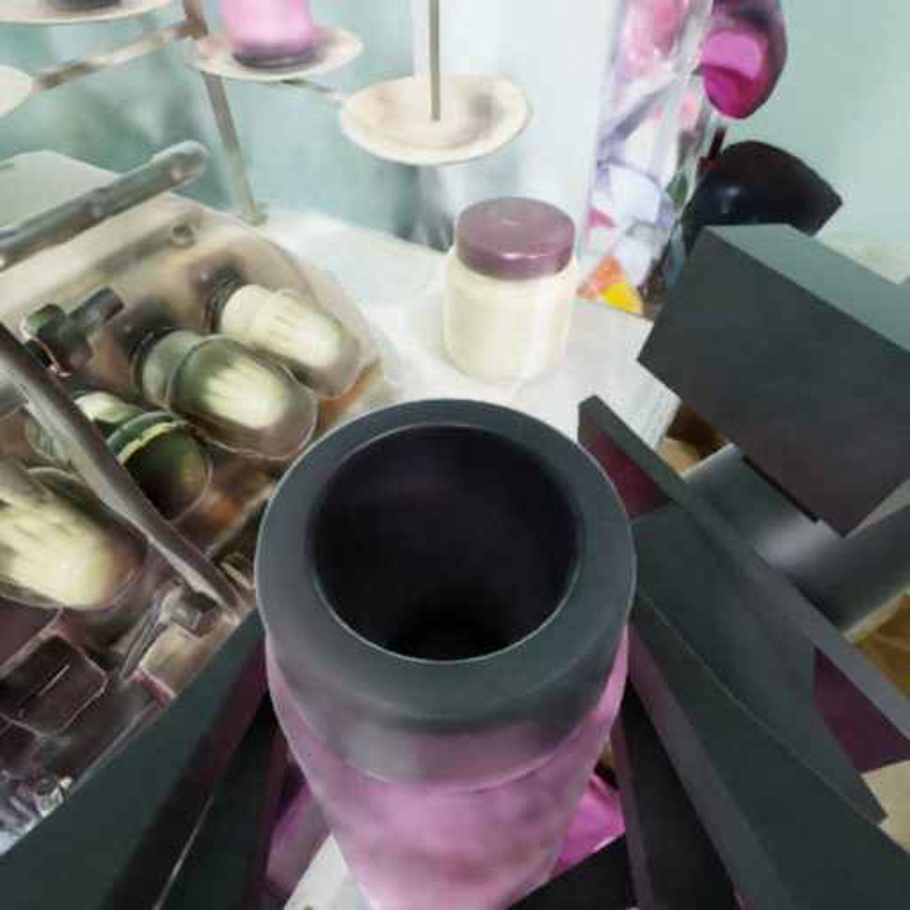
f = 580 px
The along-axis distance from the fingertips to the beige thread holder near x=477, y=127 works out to 14.0 in.
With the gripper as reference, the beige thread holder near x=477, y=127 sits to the right.
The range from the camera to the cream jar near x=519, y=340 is 15.6 in.
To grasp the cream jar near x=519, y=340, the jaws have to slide right.
